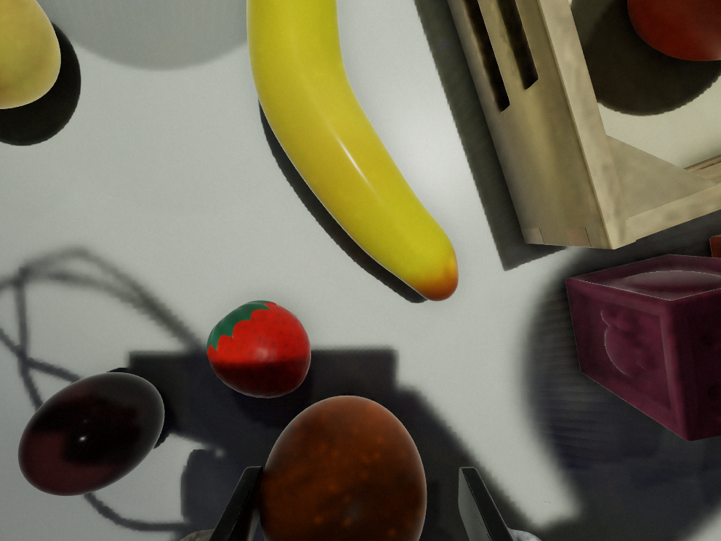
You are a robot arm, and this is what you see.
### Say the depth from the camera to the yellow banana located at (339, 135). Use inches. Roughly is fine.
Around 4 inches.

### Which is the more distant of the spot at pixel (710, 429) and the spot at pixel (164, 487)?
The spot at pixel (164, 487).

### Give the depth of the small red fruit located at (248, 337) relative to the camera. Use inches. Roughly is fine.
Around 5 inches.

